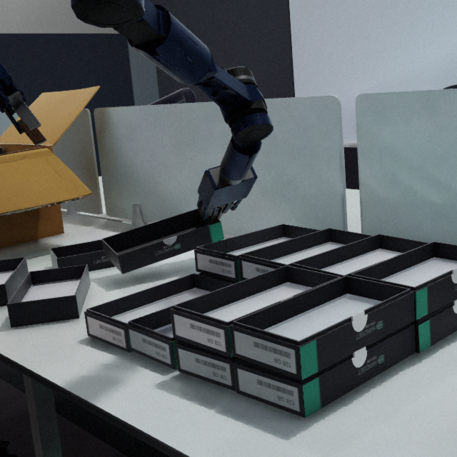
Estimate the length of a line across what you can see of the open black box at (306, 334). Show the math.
Physical span ~ 21.8 cm
Opposite edges: (244, 360), (412, 291)
Span in pixels = sqrt((412 - 244)**2 + (360 - 291)**2) = 182 px
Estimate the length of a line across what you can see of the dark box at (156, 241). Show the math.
Physical span ~ 21.6 cm
Opposite edges: (107, 258), (220, 221)
Span in pixels = sqrt((220 - 107)**2 + (258 - 221)**2) = 119 px
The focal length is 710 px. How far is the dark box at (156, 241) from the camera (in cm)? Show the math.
Depth = focal length * physical span / span in pixels = 710 * 21.6 / 119 = 128.9 cm
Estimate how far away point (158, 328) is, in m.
0.973
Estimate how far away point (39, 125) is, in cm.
125.9
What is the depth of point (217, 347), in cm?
80.1
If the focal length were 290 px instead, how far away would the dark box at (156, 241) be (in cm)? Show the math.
Depth = focal length * physical span / span in pixels = 290 * 21.6 / 119 = 52.6 cm
